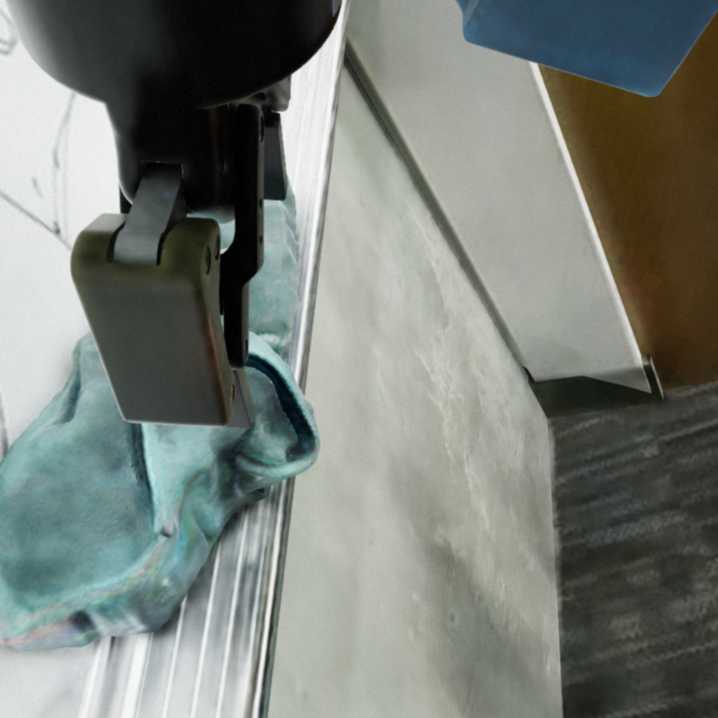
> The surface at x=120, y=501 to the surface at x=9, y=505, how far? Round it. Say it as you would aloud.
Four centimetres.
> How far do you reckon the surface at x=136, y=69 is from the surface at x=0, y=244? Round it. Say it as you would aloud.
Twenty centimetres.
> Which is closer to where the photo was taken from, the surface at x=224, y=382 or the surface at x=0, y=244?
The surface at x=224, y=382.
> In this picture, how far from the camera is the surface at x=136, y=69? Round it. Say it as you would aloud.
Eighteen centimetres.
